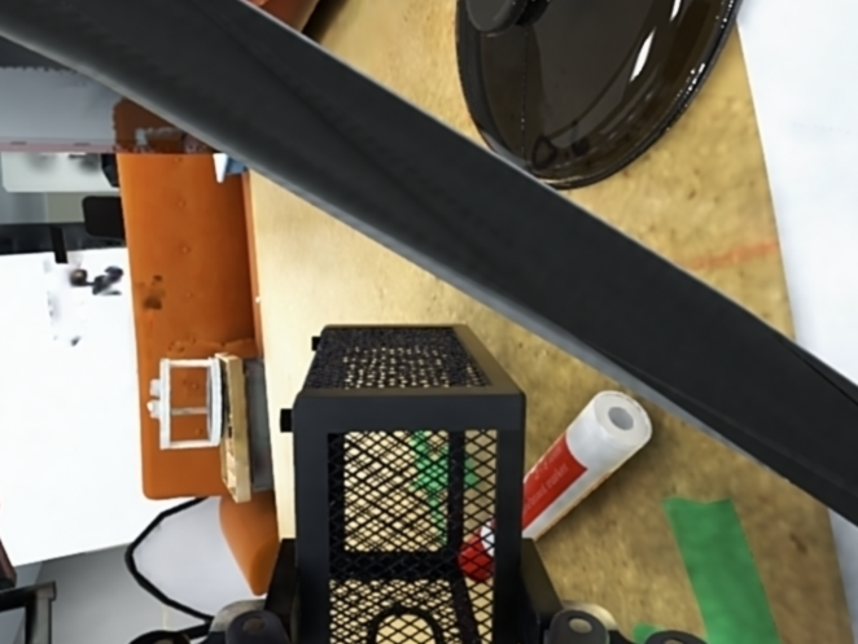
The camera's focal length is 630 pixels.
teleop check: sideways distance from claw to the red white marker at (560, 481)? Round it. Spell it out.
right by five centimetres
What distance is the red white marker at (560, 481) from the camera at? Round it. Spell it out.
twenty centimetres
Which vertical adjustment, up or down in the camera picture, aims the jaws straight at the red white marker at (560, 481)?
up
